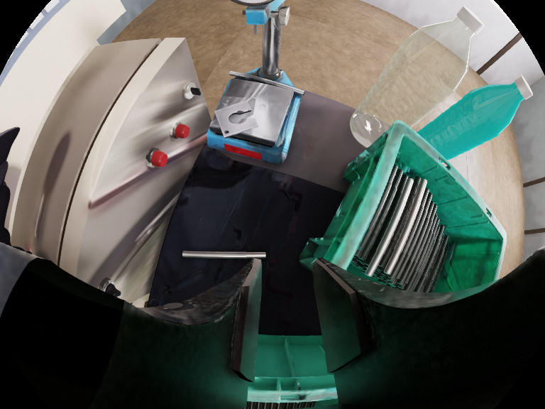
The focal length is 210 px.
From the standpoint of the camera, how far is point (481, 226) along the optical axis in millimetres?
219

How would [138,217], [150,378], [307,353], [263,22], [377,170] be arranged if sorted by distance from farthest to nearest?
[307,353] > [138,217] > [377,170] > [263,22] > [150,378]

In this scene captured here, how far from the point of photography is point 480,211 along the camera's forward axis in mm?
201

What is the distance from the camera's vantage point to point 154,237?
282 mm

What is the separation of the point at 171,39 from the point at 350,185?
34.2 centimetres

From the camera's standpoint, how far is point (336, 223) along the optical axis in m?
0.296

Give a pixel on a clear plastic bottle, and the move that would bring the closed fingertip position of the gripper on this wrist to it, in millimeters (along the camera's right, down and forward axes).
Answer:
(431, 72), offset (170, -177, 37)

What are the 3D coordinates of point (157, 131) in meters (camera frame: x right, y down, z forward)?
(-0.133, -0.085, 0.206)

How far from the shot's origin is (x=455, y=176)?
0.199 m

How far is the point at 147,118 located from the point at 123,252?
158 millimetres

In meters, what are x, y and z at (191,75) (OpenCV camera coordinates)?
(-0.106, -0.169, 0.222)

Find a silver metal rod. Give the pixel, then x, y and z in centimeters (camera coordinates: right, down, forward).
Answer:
(389,270), at (13.3, 7.6, 20.3)

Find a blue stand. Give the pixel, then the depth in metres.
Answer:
(275, 125), 0.295 metres

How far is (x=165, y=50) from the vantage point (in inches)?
6.36

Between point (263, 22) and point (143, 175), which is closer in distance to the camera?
point (263, 22)

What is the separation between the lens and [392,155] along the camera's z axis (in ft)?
0.644

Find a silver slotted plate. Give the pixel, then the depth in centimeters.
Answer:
(243, 124), 28.5 centimeters

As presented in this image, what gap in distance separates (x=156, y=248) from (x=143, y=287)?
0.227 ft

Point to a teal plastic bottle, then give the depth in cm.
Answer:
(477,119), 17.2 cm

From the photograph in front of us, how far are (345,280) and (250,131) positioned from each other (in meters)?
0.266

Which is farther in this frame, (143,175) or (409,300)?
(143,175)

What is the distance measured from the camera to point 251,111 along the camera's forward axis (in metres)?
0.295
